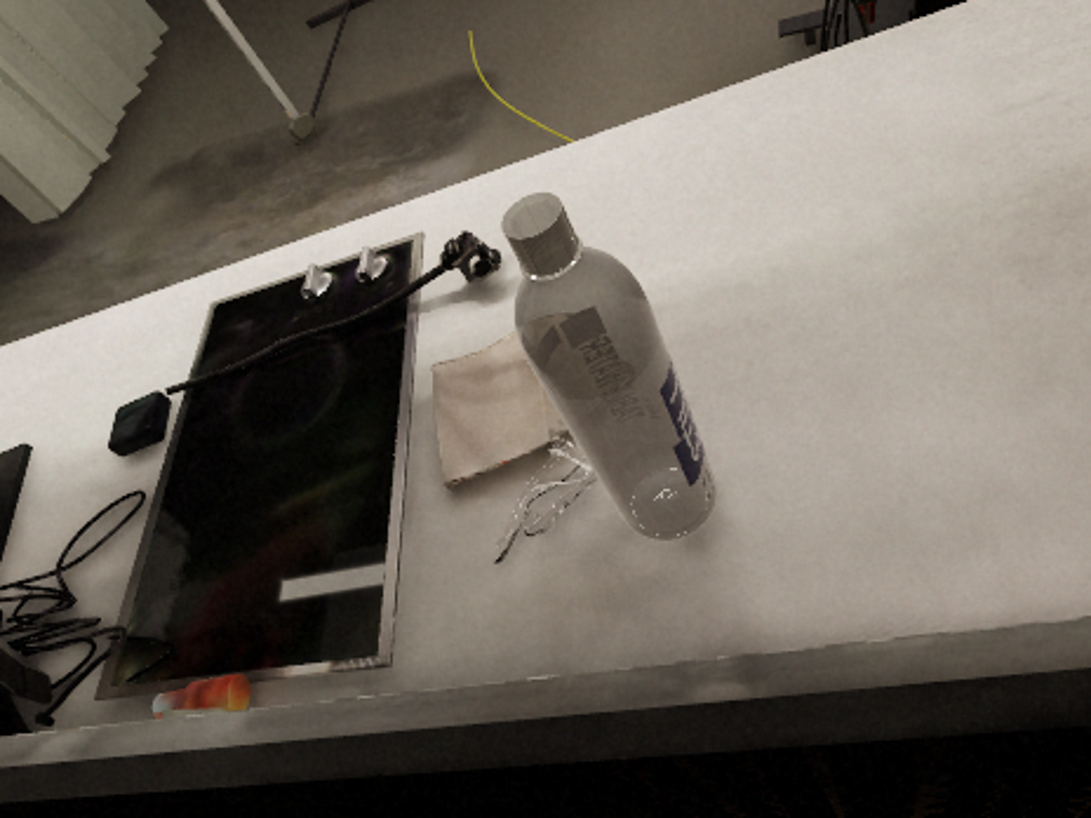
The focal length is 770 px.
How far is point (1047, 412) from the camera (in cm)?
49.7
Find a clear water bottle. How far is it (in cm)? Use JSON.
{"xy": [612, 339], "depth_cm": 38.5}
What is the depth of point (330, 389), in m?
0.797
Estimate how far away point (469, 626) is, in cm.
58.3
